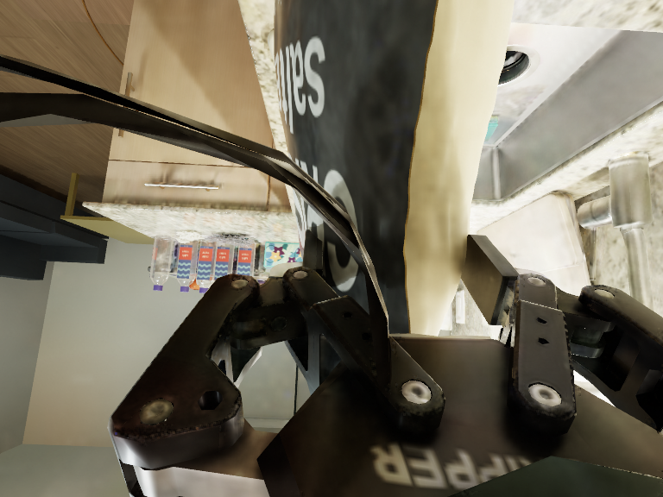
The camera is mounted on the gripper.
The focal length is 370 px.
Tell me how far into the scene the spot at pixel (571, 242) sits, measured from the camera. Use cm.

70 cm

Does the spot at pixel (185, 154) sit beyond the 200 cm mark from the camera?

no

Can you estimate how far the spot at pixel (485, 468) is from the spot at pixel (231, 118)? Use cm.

116 cm

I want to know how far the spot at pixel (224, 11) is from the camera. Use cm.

116 cm

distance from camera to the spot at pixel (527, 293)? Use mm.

114 mm

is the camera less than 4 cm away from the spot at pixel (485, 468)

no

